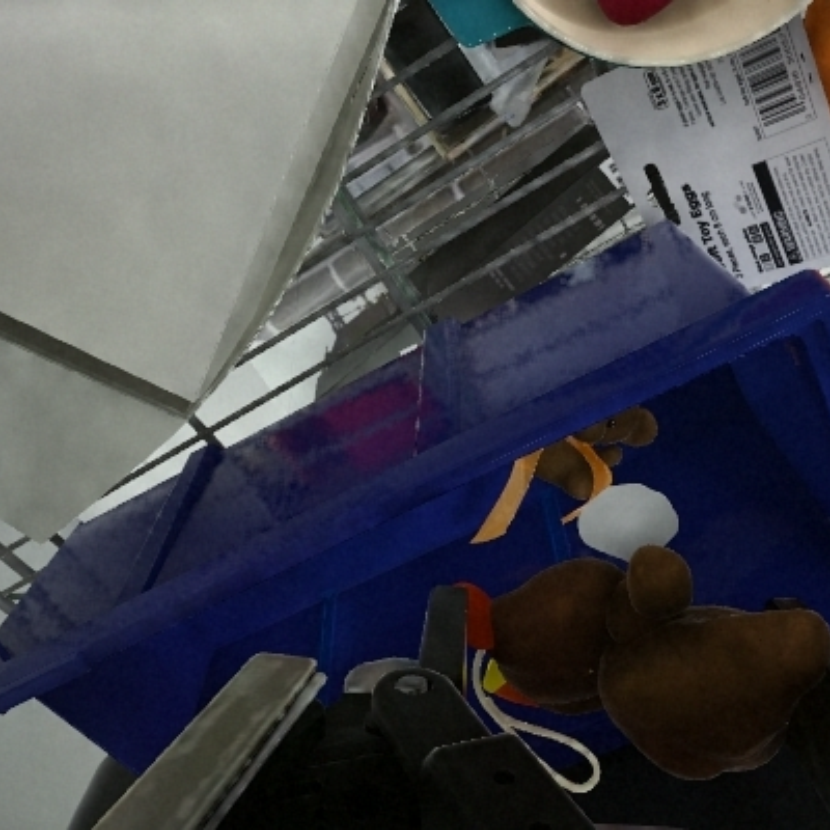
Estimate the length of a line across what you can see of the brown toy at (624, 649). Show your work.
Physical span: about 5.3 cm
Edges: (531, 578), (769, 761)
Span in the image = sqrt((769 - 531)^2 + (761 - 578)^2) = 300 px
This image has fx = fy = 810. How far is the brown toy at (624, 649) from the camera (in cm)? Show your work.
Depth = focal length * physical span / span in the image = 810 * 5.3 / 300 = 14.3 cm
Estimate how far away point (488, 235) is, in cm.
85.5
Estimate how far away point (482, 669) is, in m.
0.33
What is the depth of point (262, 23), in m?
0.16
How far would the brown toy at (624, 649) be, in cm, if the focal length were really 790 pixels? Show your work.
Depth = focal length * physical span / span in the image = 790 * 5.3 / 300 = 14.0 cm
